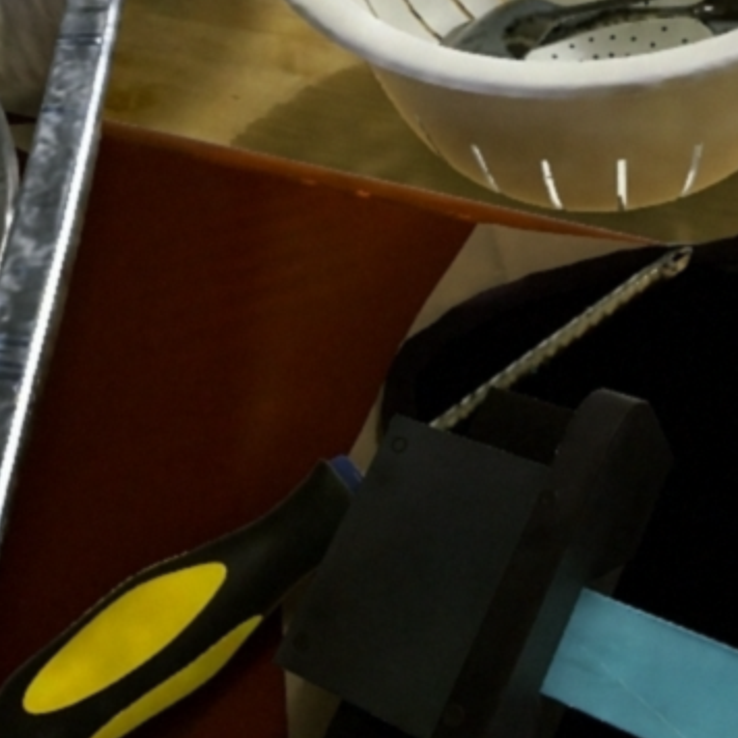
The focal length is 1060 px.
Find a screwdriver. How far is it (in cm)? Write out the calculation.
Pixel: (179, 633)
Opposite edges: (149, 567), (222, 665)
Apparent size = sqrt((222 - 149)^2 + (665 - 567)^2) = 122 px
Actual size ≈ 2.8 cm
Depth = focal length * actual size / apparent size = 1060 * 2.8 / 122 = 24.3 cm
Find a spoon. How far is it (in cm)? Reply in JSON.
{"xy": [508, 23], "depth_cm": 47.5}
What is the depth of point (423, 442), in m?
0.214
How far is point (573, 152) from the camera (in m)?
0.391
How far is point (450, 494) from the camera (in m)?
0.207
